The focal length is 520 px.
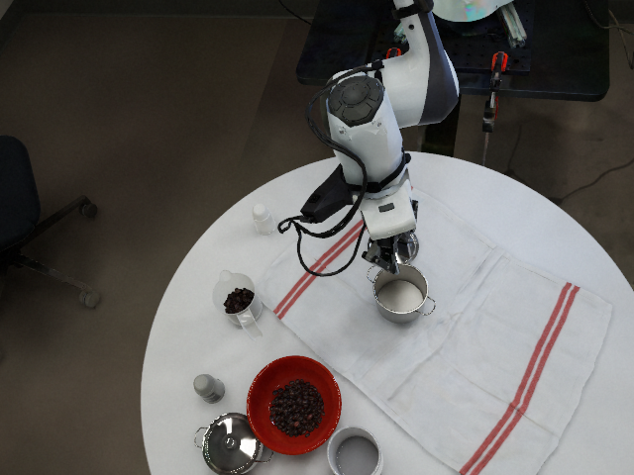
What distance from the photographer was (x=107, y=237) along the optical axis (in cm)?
204.6

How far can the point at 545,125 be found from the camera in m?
2.00

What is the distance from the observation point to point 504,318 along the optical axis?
94.2cm

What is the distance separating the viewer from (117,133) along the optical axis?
231.3 centimetres

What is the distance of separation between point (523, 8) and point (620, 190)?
1.02 meters

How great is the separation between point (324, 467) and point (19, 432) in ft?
4.47

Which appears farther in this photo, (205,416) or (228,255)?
(228,255)

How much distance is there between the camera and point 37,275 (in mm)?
2009

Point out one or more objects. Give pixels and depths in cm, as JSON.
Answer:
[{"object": "red bowl", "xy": [266, 385], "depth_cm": 91.3}, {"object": "clear plastic jug", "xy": [252, 330], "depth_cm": 94.0}, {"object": "steel pot", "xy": [409, 300], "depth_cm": 97.8}, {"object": "white mug", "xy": [346, 441], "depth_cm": 87.3}, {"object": "white small bottle", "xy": [264, 215], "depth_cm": 103.9}]

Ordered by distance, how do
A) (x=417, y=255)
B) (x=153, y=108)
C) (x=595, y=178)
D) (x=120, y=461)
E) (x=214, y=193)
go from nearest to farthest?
(x=417, y=255) < (x=120, y=461) < (x=595, y=178) < (x=214, y=193) < (x=153, y=108)

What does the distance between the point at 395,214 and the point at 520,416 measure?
0.43 m

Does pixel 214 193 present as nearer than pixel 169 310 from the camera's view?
No

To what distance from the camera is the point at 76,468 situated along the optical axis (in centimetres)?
163.5

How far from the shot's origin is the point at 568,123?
6.542 ft

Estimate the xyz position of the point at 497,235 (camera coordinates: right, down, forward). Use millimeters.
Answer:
(349, -5, 1021)

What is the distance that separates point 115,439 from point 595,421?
1418mm

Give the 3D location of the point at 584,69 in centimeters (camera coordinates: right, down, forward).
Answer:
(50.2, -31.5, 99.8)

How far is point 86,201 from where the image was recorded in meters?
2.05
